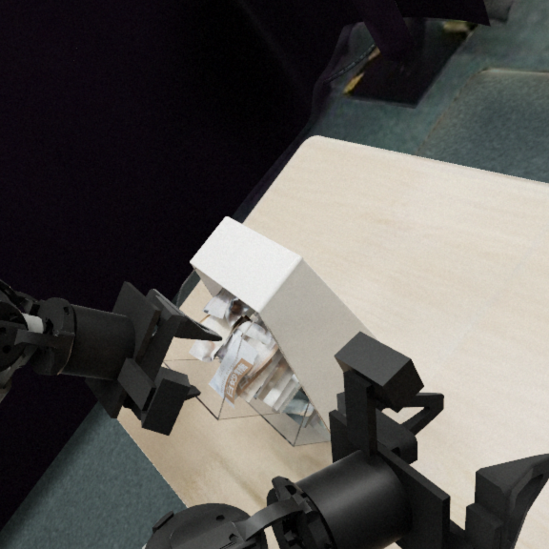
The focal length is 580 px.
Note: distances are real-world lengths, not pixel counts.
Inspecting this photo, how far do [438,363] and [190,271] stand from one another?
1500mm

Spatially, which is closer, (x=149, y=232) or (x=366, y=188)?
(x=366, y=188)

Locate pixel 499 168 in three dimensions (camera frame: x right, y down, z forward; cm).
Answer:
(63.8, -29.9, 171.1)

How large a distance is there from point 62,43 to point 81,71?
0.085 metres

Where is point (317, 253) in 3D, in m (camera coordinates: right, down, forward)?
(0.064, -0.031, 0.889)

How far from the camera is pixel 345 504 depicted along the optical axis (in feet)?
1.071

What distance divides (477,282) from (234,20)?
4.800 ft

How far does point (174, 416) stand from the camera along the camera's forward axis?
0.427 metres

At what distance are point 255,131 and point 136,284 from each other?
0.679m

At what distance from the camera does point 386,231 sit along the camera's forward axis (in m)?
0.836

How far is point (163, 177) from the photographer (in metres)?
1.919

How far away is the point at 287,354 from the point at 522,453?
0.253 meters

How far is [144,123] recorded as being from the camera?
1837 millimetres

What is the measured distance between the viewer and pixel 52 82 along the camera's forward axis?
63.61 inches

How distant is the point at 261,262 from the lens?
0.562 metres

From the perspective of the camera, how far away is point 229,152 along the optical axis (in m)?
2.033

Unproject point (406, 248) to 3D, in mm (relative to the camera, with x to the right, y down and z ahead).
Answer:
(177, -34, 800)

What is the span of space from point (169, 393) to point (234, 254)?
205 millimetres

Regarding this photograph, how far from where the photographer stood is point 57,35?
5.275 feet
